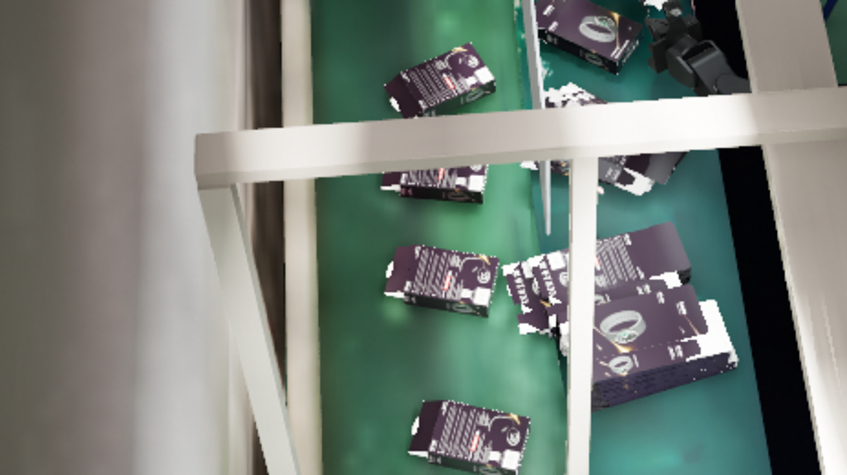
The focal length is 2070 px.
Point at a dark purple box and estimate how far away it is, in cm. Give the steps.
Location: (445, 282)
Edge pixels: (388, 270), (495, 288)
Size in the image = √((495 − 388)² + (288 − 270)²) = 109 px
Real size ≈ 19.5 cm
Depth = focal length × real size ÷ size in the image = 2070 × 19.5 ÷ 109 = 370.3 cm
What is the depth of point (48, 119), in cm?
196.2
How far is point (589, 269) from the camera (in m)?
2.69
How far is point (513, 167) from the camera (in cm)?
378.0
